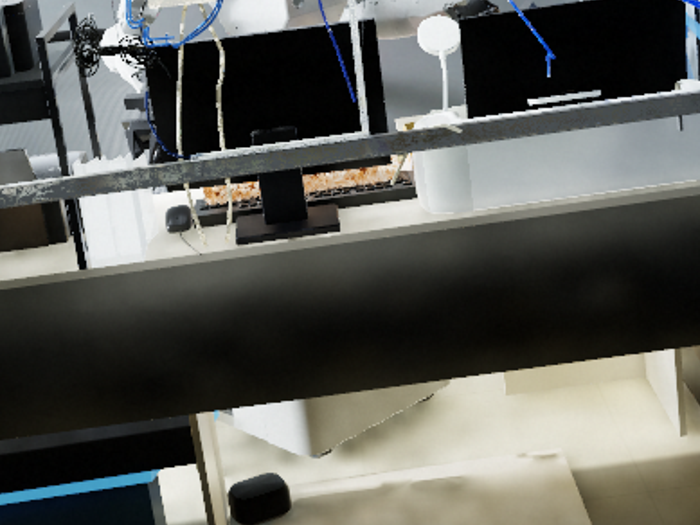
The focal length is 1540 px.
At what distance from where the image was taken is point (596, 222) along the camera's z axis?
294.8 cm

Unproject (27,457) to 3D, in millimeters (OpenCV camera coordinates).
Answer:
(-668, 404, 3220)

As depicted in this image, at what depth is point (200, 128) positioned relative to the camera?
294.4cm

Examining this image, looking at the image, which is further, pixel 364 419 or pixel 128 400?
pixel 364 419

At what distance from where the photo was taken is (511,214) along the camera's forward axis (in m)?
2.931

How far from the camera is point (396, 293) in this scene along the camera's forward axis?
297.9 centimetres

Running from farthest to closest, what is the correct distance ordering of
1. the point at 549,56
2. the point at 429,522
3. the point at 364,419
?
the point at 364,419, the point at 429,522, the point at 549,56

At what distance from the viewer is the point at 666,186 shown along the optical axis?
2.951 metres

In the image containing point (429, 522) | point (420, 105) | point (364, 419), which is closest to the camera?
point (429, 522)

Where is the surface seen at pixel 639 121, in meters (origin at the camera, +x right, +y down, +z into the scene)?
(0.536, -0.261, 2.849)

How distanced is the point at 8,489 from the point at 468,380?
1.280 m

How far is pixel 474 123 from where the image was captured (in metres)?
2.836

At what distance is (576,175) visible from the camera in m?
2.933

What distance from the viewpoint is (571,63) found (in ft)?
10.020

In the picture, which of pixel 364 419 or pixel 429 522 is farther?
pixel 364 419

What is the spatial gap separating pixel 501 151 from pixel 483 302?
0.984ft

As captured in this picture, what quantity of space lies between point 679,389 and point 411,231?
0.936 metres

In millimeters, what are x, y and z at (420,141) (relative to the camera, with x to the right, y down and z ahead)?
(131, -226, 2861)

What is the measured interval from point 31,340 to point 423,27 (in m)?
0.996

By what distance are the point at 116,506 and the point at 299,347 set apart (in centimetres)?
59.5

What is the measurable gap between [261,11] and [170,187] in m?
0.591

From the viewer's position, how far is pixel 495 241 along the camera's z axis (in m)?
2.952
